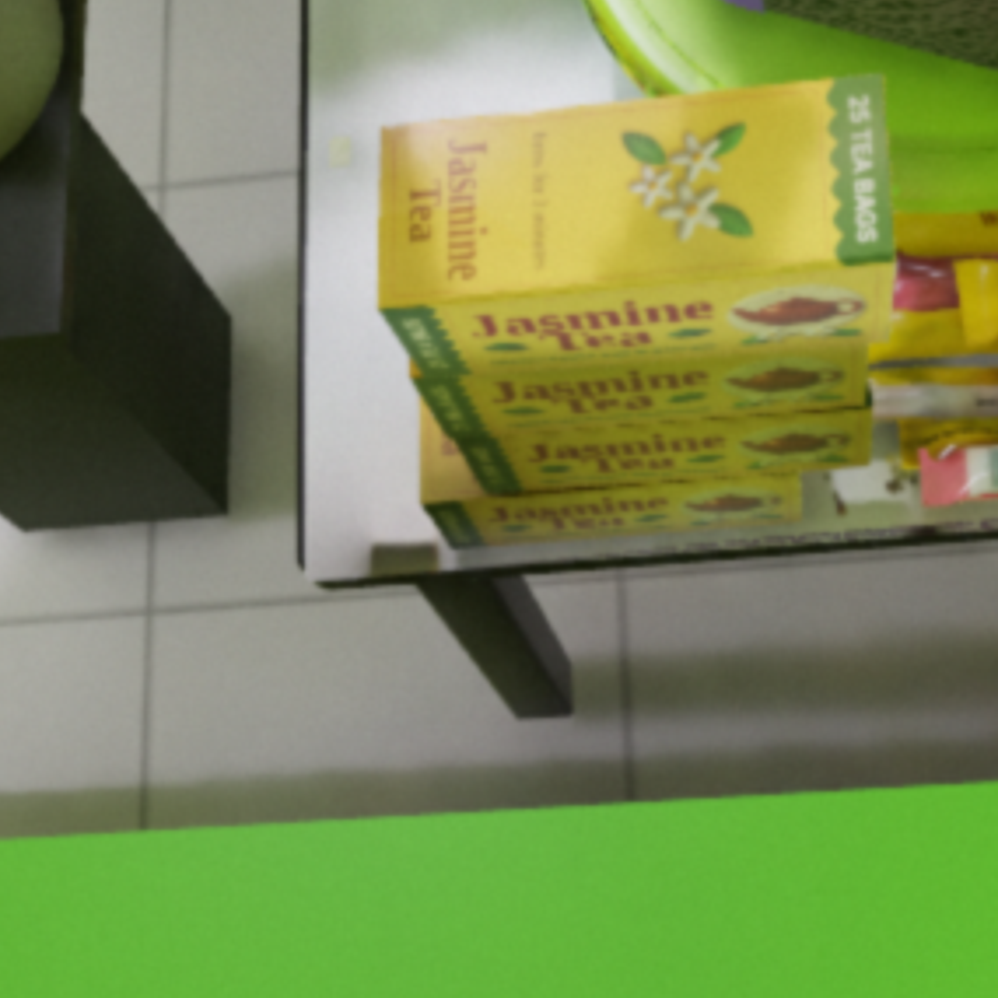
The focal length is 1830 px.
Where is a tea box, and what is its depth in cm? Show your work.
Pixel: (691, 442)
Endpoints: (477, 477), (871, 424)
Apparent span = √((871 - 477)² + (477 - 424)²) = 398 px
Real span ≈ 14.0 cm
Distance from the camera = focal length × real span / apparent span = 1830 × 14.0 / 398 = 64.4 cm
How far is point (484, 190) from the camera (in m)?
0.501
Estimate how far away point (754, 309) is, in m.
0.507
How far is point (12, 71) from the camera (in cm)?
78.1
